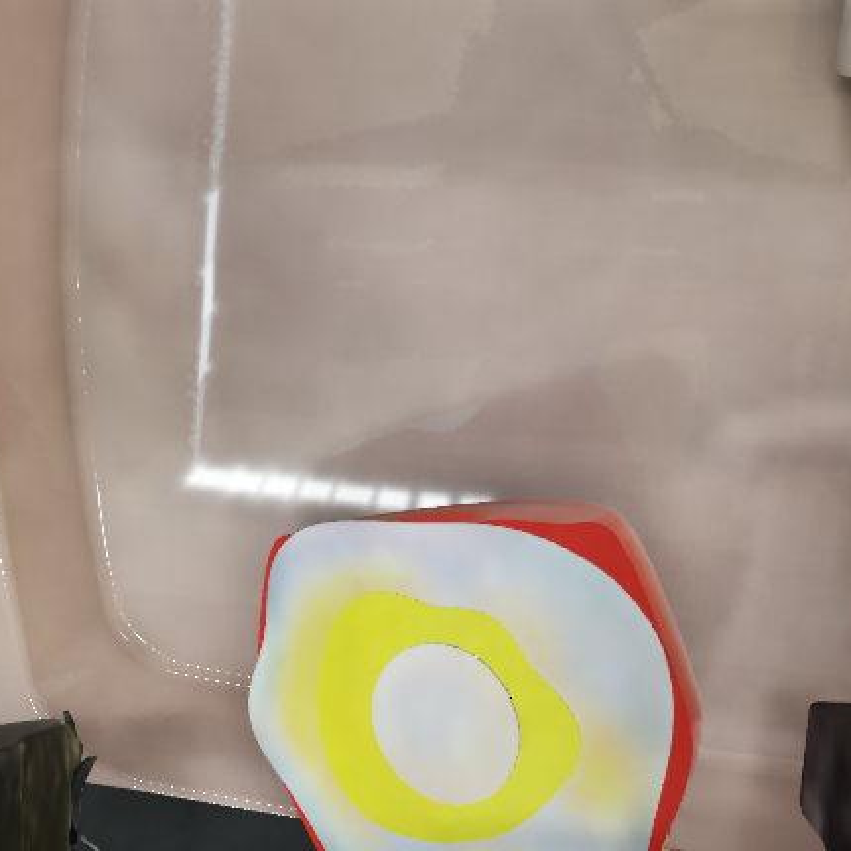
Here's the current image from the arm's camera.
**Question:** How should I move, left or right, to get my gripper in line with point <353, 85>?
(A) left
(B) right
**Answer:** (A)

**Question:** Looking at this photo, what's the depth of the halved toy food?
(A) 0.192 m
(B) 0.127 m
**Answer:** (B)

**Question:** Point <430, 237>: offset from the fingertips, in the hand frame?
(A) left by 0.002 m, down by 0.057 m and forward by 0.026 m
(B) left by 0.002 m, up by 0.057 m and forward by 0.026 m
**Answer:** (B)

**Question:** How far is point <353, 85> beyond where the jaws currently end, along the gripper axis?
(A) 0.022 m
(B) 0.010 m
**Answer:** (A)

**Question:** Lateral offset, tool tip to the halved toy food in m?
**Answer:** Right by 0.005 m

